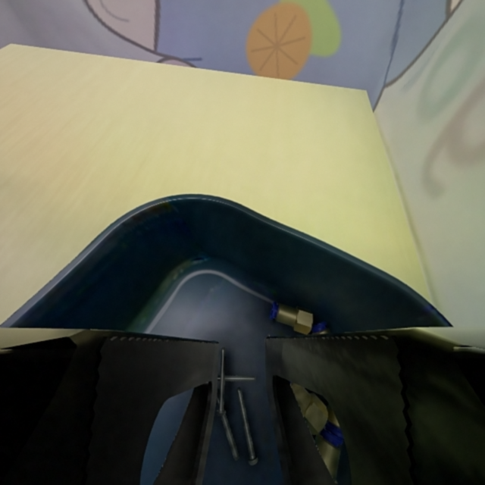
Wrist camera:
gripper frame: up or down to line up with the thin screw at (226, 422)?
down
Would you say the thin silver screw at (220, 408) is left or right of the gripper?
left
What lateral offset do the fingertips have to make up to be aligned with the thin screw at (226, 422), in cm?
0.9 to the left
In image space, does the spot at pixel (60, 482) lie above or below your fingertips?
Below.
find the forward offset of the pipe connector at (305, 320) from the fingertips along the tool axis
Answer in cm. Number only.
4.4
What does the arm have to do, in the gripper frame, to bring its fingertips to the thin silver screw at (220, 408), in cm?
1.2 to the left / 4.3 down / 3.3 forward
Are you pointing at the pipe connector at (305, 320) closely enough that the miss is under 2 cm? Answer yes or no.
No.
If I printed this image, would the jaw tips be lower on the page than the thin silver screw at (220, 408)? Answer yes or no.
No.
